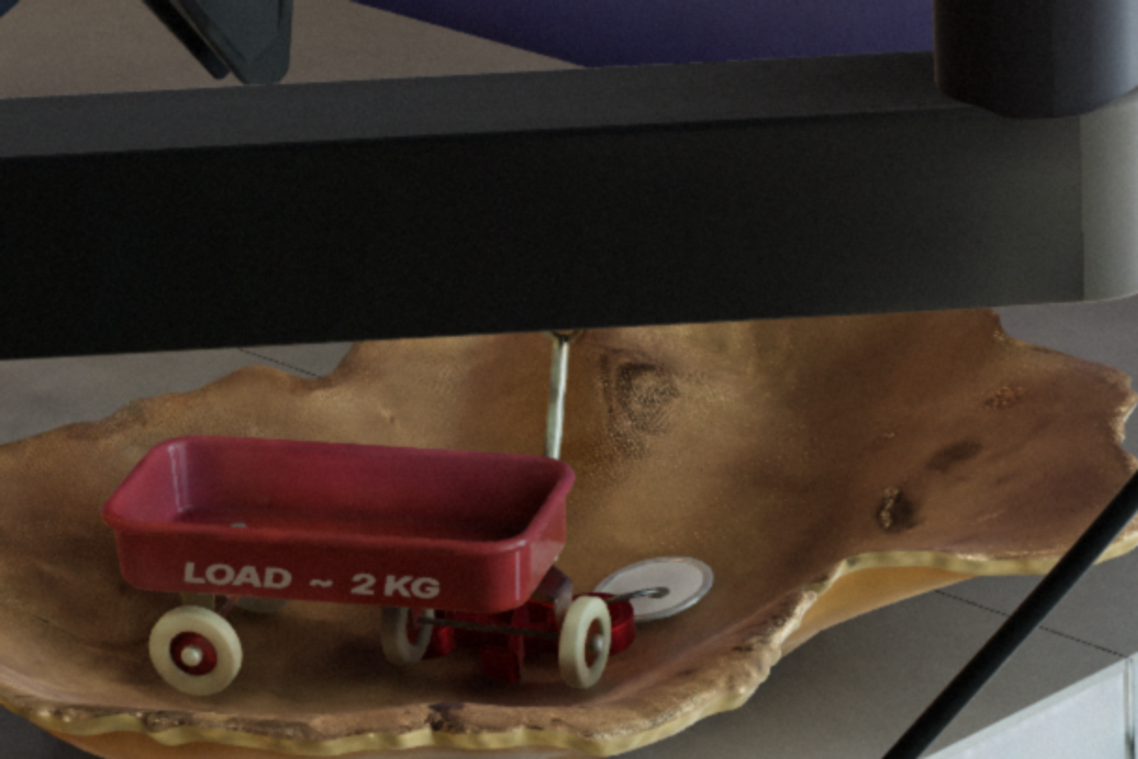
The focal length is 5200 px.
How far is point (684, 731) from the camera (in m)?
1.177
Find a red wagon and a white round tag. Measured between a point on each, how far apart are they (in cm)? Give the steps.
Red wagon: pixel (294, 505), depth ≈ 119.7 cm
White round tag: pixel (675, 584), depth ≈ 121.7 cm
Gap across the image ≈ 8.8 cm
Depth gap = 121.7 − 119.7 = 2.0 cm
Distance = √(gap across the image² + depth gap²) = √(8.8² + 2.0²) = 9.0 cm
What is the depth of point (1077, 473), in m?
1.178
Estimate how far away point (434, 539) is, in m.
1.143
